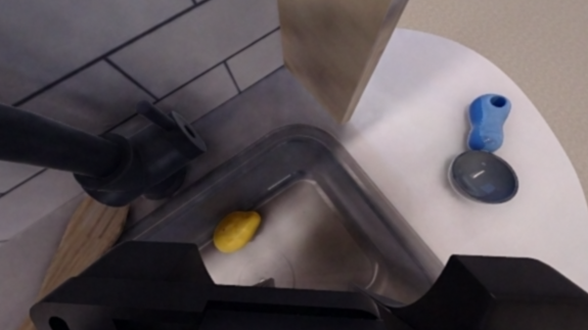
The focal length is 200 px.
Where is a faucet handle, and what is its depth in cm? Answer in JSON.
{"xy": [183, 135], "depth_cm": 12.1}
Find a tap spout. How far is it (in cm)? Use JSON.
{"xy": [77, 152], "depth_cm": 8.9}
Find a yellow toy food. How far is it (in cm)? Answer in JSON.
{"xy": [236, 237], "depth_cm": 16.9}
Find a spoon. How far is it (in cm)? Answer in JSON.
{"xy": [464, 174], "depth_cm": 14.5}
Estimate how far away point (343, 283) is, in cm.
18.3
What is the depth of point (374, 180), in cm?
14.8
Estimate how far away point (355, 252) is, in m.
0.189
